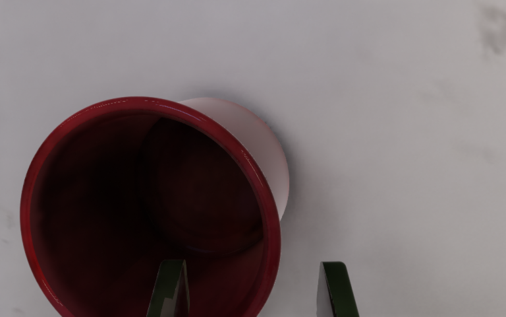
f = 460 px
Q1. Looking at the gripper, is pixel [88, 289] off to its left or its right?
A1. Left.

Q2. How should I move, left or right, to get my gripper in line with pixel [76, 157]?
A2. Left.

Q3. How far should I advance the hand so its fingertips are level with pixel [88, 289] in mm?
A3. 27 mm.

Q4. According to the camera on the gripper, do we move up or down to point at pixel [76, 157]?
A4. Up.

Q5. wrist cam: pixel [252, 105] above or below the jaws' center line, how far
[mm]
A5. 9 mm up.

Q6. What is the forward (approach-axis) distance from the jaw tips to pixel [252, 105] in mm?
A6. 112 mm.

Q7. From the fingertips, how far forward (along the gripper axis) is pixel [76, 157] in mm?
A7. 51 mm.

